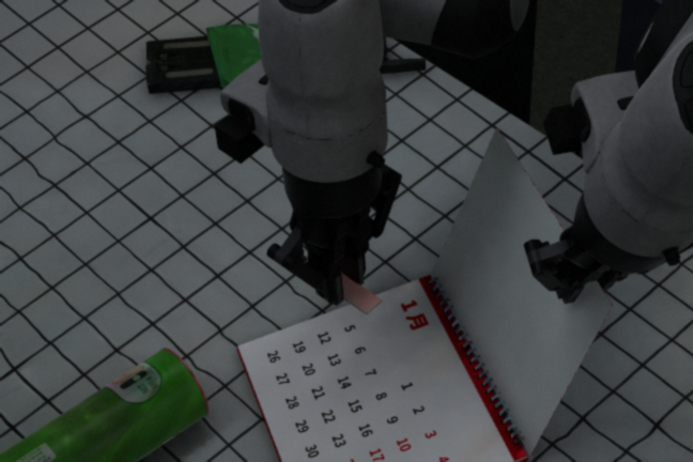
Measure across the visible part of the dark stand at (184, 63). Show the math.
Physical span ≈ 6.6 cm
Edges: (145, 68), (214, 61)
Span in the image = sqrt((214 - 145)^2 + (68 - 61)^2) = 69 px
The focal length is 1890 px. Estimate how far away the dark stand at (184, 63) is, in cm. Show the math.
Depth = focal length * physical span / span in the image = 1890 * 6.6 / 69 = 180.8 cm
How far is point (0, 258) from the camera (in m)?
1.671
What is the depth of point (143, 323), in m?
1.624
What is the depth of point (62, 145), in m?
1.756
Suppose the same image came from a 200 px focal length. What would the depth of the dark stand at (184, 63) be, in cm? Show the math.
Depth = focal length * physical span / span in the image = 200 * 6.6 / 69 = 19.1 cm
